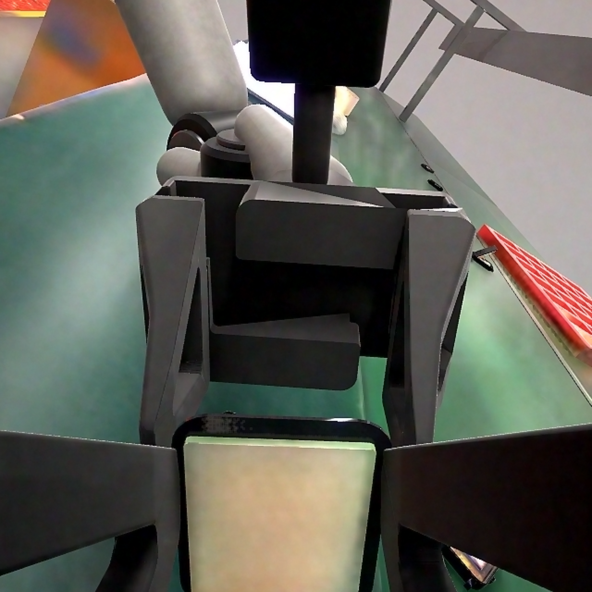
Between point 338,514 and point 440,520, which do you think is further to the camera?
point 338,514

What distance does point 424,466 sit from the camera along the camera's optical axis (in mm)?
62

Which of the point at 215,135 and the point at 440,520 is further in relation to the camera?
the point at 215,135

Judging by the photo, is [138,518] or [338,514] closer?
[138,518]

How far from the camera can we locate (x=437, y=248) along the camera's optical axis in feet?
0.509

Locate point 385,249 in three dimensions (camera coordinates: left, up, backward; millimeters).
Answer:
(-28, 15, -176)

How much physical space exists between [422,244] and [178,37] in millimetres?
235

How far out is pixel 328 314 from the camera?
0.693ft

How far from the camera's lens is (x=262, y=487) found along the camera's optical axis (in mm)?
89

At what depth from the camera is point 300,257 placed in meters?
0.178

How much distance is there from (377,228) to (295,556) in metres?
0.104

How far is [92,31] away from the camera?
177.0 centimetres

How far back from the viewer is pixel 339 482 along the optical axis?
88 mm

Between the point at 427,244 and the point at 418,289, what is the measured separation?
1.8 centimetres

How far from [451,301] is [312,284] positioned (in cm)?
7.1

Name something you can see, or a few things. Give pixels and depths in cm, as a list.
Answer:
- red tray [561,303]: 114.1 cm

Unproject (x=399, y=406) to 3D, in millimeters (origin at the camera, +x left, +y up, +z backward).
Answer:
(-28, -30, -155)

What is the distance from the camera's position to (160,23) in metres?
0.322
